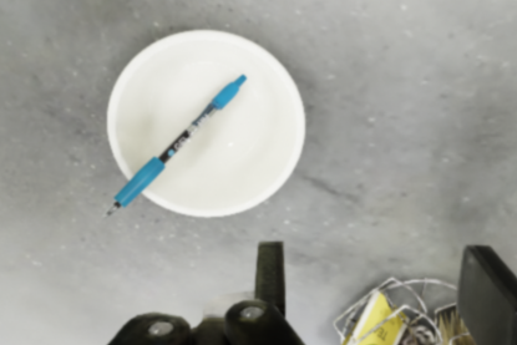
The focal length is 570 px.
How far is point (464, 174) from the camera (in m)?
0.48
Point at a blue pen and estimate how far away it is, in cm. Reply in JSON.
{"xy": [142, 174], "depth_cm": 38.4}
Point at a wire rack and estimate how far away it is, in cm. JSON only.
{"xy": [421, 343], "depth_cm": 55.7}
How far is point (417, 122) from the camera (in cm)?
45.9
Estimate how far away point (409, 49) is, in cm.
43.1
